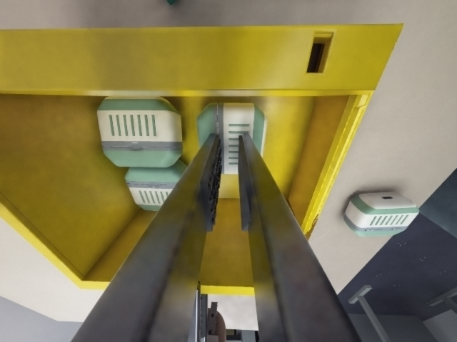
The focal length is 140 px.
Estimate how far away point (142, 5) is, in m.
0.08
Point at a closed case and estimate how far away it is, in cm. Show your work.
Pixel: (143, 140)
Endpoints: (139, 96), (139, 166)
Size in the image = 166 - 96 = 70 px
Real size ~ 4.1 cm
Depth = focal length * real size / size in the image = 140 * 4.1 / 70 = 8.2 cm
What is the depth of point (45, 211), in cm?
6.4
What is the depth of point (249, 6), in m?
0.08
